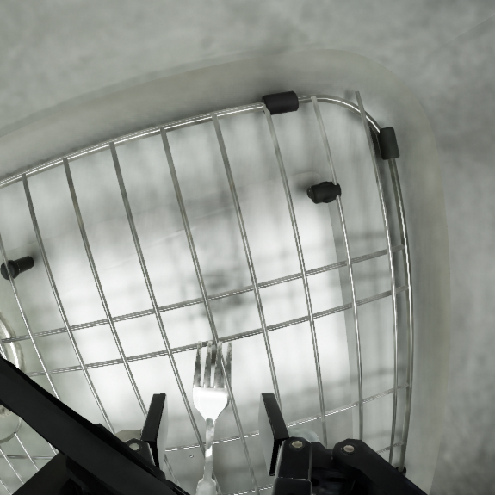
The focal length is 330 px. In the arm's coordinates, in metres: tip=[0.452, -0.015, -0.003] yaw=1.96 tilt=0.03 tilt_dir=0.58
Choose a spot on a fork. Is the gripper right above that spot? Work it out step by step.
Fork: pixel (213, 400)
Spot straight below the gripper: (211, 354)
Gap right in the picture ≈ 0.001 m
Gap up in the picture ≈ -0.018 m
Picture right, in the arm's axes = (cos(yaw), sin(yaw)) = (cos(1.96), sin(1.96)) = (-0.379, 0.925)
Picture up, in the arm's axes = (-sin(yaw), cos(yaw)) = (-0.925, -0.379)
Move = gap right × picture right + gap up × picture up = 0.001 × (-0.379, 0.925) + (-0.018) × (-0.925, -0.379) = (0.016, 0.008) m
Goal = tip + move = (0.452, -0.015) + (0.016, 0.008) = (0.468, -0.007) m
Distance to move = √(0.016² + 0.008²) = 0.018 m
Lined up (within 0.02 m)? 0.018 < 0.02, so yes
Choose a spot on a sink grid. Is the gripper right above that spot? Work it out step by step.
Sink grid: pixel (385, 138)
Spot straight below the gripper: (211, 354)
Gap right in the picture ≈ 0.097 m
Gap up in the picture ≈ 0.135 m
Picture right, in the arm's axes = (cos(yaw), sin(yaw)) = (cos(1.96), sin(1.96)) = (-0.379, 0.925)
Picture up, in the arm's axes = (-sin(yaw), cos(yaw)) = (-0.925, -0.379)
Move = gap right × picture right + gap up × picture up = 0.097 × (-0.379, 0.925) + 0.135 × (-0.925, -0.379) = (-0.162, 0.039) m
Goal = tip + move = (0.452, -0.015) + (-0.162, 0.039) = (0.290, 0.024) m
Distance to move = √((-0.162)² + 0.039²) = 0.167 m
Lined up (within 0.02 m)? 0.167 ≥ 0.02, so no
